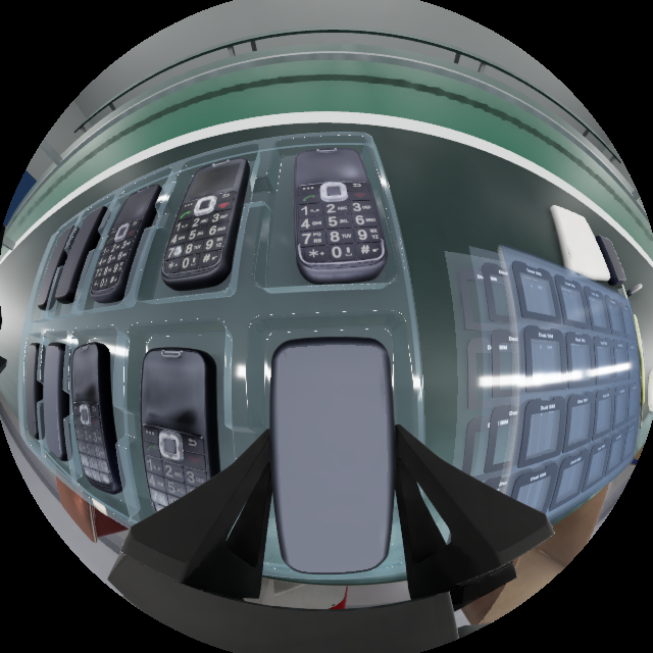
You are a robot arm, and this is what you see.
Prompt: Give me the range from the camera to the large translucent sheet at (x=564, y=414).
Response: Its depth is about 3.7 in.

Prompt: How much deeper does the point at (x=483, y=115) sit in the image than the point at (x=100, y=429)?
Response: It's 4.7 in farther away.

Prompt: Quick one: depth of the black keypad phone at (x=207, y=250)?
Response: Somewhere near 5.0 in.

